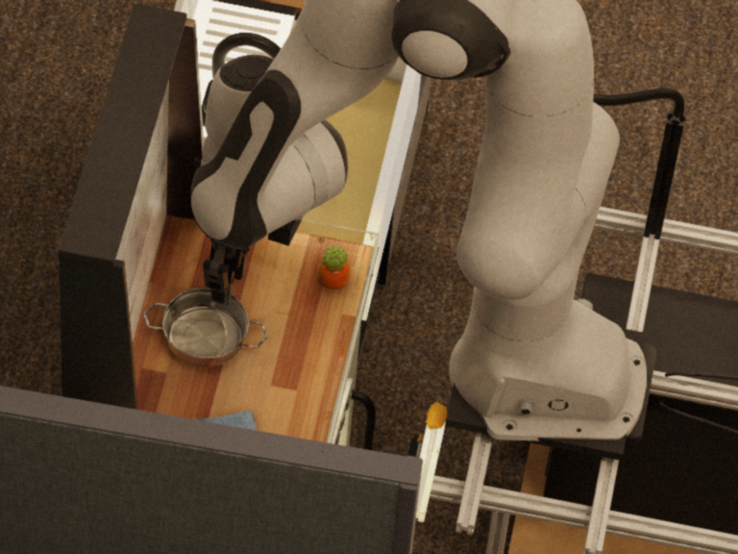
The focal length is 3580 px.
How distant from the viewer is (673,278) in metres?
4.85

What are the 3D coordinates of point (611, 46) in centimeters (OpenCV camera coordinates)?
(34.4, -32.6, 508.0)

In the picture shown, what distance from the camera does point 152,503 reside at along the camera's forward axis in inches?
151.62

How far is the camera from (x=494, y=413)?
13.222 feet

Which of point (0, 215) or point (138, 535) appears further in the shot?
point (0, 215)

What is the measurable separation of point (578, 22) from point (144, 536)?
78.2cm

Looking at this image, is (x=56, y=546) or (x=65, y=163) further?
(x=65, y=163)

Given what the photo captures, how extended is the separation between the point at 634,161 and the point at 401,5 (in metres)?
1.49

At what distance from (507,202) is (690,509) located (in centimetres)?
80.4

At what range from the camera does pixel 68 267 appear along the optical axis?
3748 mm

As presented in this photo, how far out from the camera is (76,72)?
4997 millimetres

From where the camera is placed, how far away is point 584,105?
11.958ft

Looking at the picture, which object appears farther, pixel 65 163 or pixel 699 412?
pixel 65 163

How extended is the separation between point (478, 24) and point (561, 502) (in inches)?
29.12

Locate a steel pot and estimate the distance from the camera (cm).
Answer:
[221, 337], 411.0 cm

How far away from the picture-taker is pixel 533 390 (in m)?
3.99

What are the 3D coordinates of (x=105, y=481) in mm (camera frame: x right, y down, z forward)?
(-282, 218, 3827)

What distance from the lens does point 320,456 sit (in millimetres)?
3732
